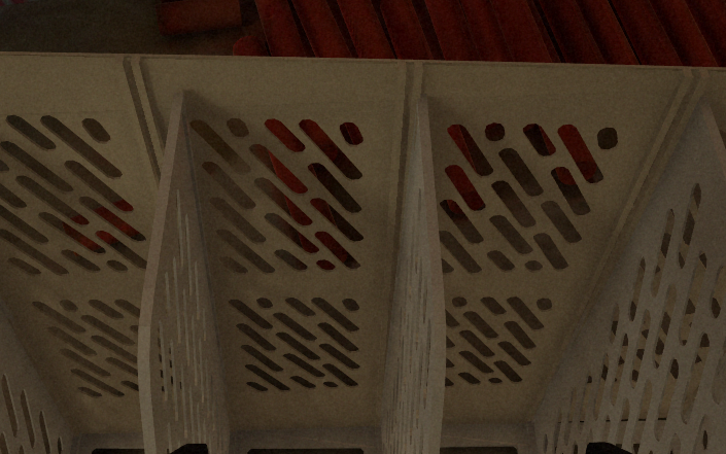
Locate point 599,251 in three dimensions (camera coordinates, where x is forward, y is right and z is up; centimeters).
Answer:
(32.6, 9.1, -1.0)

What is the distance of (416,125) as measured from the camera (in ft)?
0.864

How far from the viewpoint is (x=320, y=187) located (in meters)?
0.294

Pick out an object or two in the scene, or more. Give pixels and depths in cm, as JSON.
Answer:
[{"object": "cream perforated rack", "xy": [140, 130], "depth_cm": 26.6}]

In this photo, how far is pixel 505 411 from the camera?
0.454 metres

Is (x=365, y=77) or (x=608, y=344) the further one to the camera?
(x=608, y=344)

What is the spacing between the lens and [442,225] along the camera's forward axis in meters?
0.312

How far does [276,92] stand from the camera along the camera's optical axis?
0.839ft

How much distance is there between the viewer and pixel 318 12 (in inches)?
24.88

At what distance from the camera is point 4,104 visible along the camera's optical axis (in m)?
0.262

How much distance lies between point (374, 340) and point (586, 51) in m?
0.328

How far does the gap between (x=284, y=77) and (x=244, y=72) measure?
0.012 m

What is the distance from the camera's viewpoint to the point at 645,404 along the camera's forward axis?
0.453 meters

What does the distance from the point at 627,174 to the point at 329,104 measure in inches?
4.16

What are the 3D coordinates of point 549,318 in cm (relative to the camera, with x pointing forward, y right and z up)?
(37.0, 8.2, -4.0)

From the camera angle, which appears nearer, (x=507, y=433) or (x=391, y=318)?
(x=391, y=318)

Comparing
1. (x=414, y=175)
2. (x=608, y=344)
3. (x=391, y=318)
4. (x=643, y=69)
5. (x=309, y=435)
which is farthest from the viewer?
(x=309, y=435)

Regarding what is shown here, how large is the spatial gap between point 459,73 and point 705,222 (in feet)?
0.279
